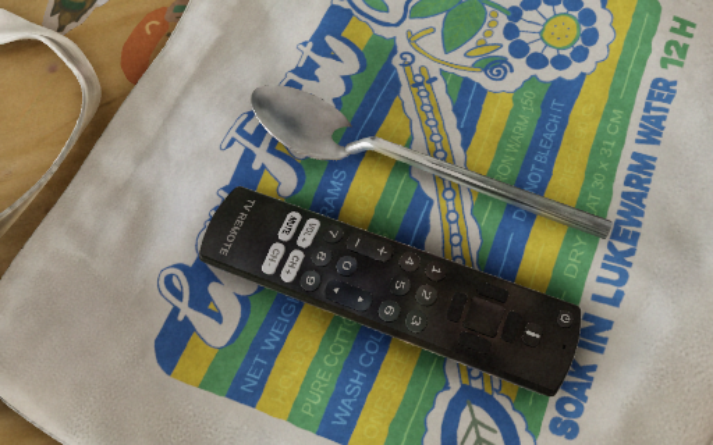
How far is the metal spoon at (x=286, y=110) from where the picture was taken? Use centimeters. The metal spoon at (x=286, y=110) lies at roughly 30.9 centimetres from the camera.
How far is the surface at (x=432, y=22) from where the picture was taken? Use centimeters. The surface at (x=432, y=22) lies at roughly 34.3 centimetres from the camera.
How far is the black remote at (x=453, y=308) from where the picture was taken? Use centimeters. The black remote at (x=453, y=308) lies at roughly 26.3 centimetres from the camera.
How far is the surface at (x=549, y=305) from where the picture was taken? Use centimeters. The surface at (x=549, y=305) lies at roughly 26.2 centimetres from the camera.
How far is the surface at (x=252, y=316) from where the picture was taken? Use centimeters. The surface at (x=252, y=316) lies at roughly 28.9 centimetres from the camera.
How far is the surface at (x=52, y=227) from where the picture was taken? Use centimeters. The surface at (x=52, y=227) lies at roughly 30.1 centimetres from the camera.
